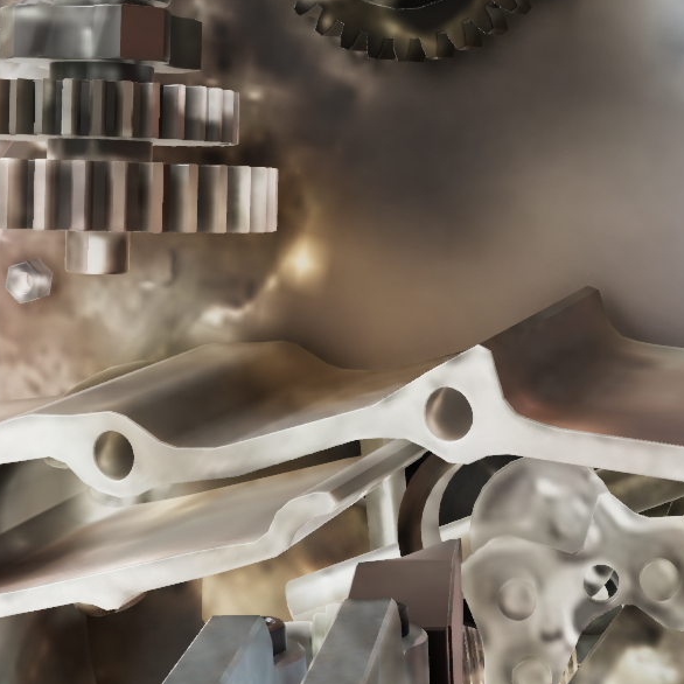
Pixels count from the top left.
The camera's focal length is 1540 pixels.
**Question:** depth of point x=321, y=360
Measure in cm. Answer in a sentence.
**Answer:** I'd estimate 28.8 cm.

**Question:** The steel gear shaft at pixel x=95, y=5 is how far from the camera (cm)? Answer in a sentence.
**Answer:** That's 25.1 cm.

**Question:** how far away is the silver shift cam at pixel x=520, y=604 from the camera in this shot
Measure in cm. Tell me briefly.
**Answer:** 21.8 cm.

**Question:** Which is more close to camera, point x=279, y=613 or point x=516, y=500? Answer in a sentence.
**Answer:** Point x=516, y=500 is closer.

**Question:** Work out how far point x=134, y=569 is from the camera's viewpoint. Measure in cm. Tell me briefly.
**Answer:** 23.8 cm.

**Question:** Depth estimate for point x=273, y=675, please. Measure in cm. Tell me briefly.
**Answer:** Looks like 15.5 cm.

